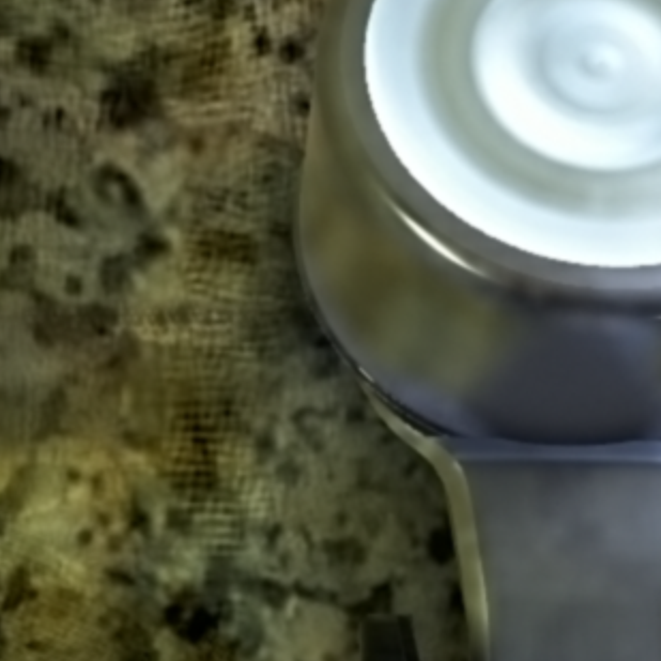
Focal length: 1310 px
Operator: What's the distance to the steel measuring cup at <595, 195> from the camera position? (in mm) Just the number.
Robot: 148
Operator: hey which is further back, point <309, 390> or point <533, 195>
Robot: point <309, 390>
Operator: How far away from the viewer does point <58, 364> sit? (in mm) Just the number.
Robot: 194
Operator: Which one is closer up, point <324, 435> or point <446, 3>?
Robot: point <446, 3>
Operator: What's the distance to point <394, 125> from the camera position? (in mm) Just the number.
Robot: 152
